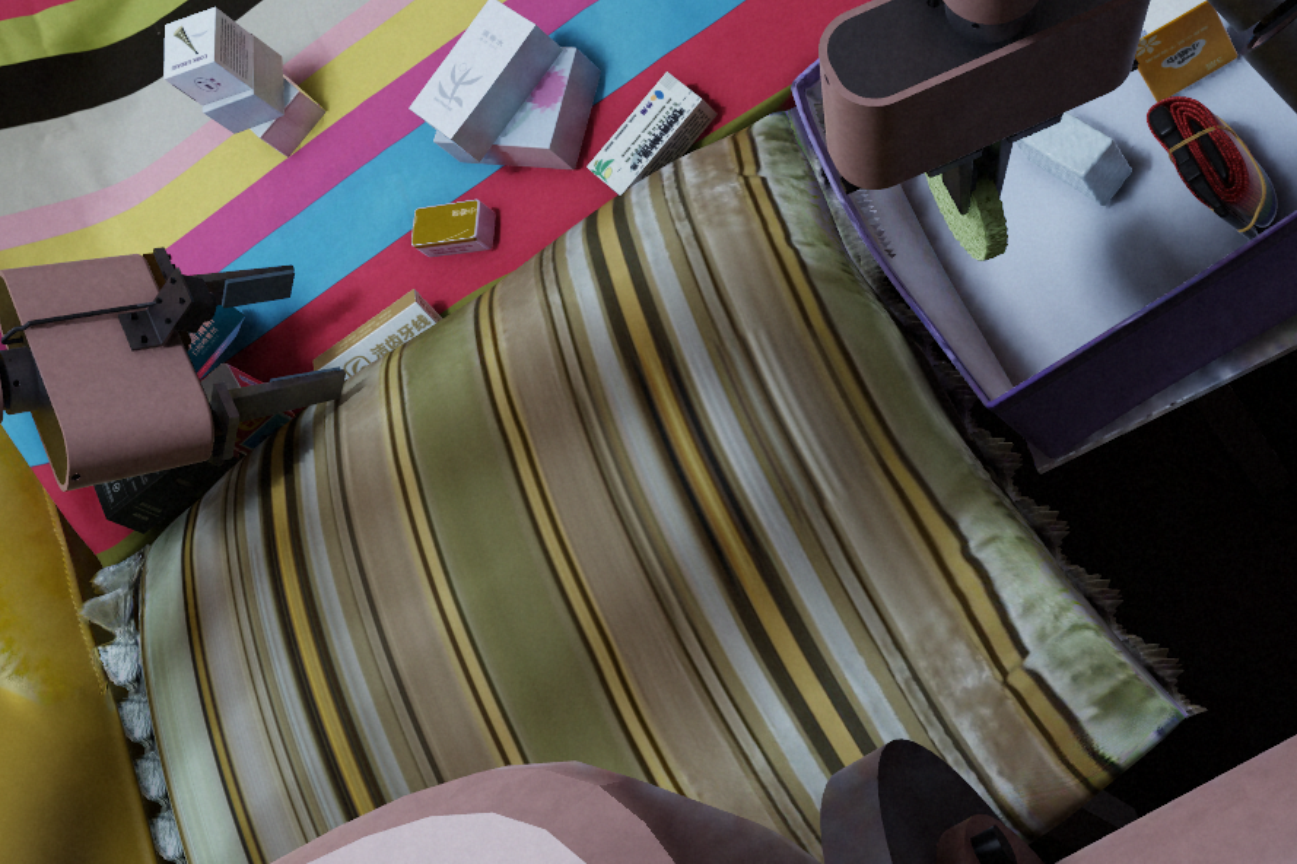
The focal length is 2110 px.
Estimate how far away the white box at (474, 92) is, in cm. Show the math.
Real size: about 8.3 cm
Opposite edges: (443, 135), (529, 20)
Size in pixels = sqrt((529 - 443)^2 + (135 - 20)^2) = 144 px
Distance = focal length * real size / size in pixels = 2110 * 8.3 / 144 = 121.6 cm
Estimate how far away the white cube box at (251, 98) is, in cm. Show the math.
Real size: about 5.8 cm
Opposite edges: (229, 130), (282, 57)
Size in pixels = sqrt((282 - 229)^2 + (130 - 57)^2) = 90 px
Distance = focal length * real size / size in pixels = 2110 * 5.8 / 90 = 136.0 cm
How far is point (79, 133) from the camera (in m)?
1.447
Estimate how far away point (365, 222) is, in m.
1.332
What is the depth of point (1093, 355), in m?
1.073
